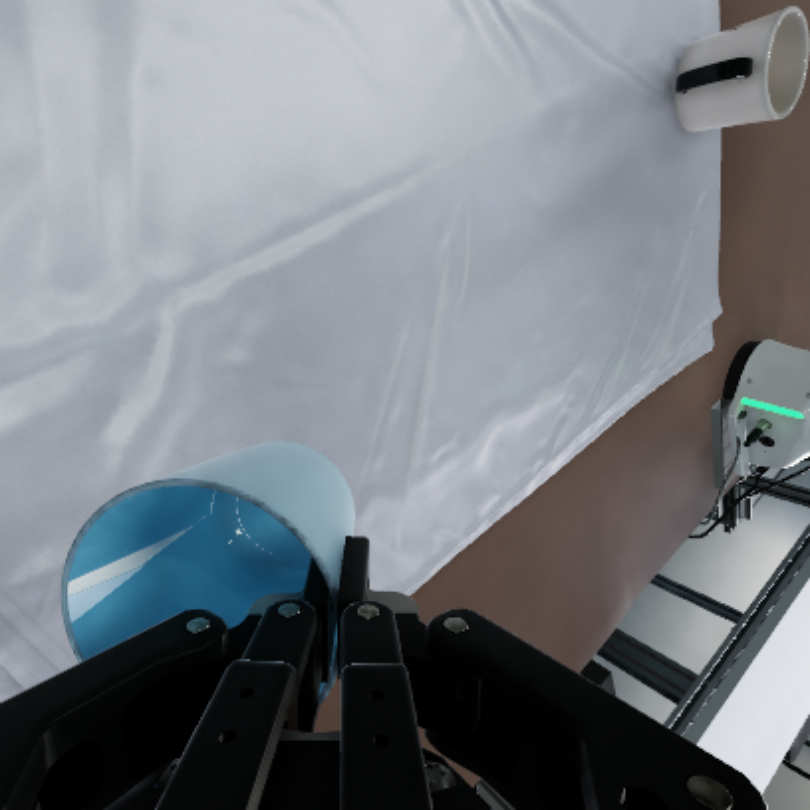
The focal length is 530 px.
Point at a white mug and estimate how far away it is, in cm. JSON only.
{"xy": [745, 86], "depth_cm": 51.8}
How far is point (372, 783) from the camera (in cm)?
7.0
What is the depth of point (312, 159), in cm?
36.0
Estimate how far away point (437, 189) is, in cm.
42.5
